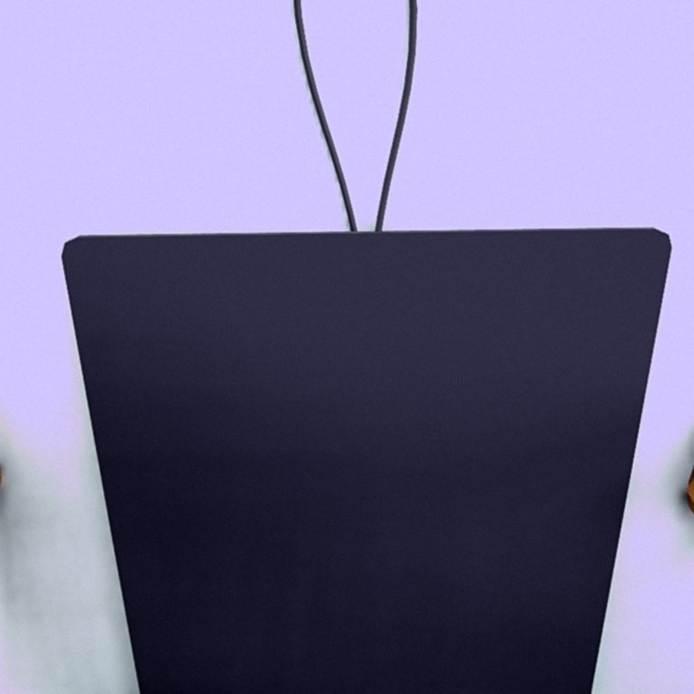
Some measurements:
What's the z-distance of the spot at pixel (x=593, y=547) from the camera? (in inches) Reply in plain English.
The estimated depth of the spot at pixel (x=593, y=547) from the camera is 3 in.
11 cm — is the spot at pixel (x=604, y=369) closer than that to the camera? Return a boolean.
True
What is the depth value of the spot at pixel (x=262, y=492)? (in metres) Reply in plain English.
The range from the camera to the spot at pixel (x=262, y=492) is 0.07 m.
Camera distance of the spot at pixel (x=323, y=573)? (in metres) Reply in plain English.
Seen from the camera, the spot at pixel (x=323, y=573) lies at a depth of 0.07 m.
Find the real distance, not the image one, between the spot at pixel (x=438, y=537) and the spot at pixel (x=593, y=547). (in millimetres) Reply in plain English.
The actual distance between the spot at pixel (x=438, y=537) and the spot at pixel (x=593, y=547) is close to 15 mm.
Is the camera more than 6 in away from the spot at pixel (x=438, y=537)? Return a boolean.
False
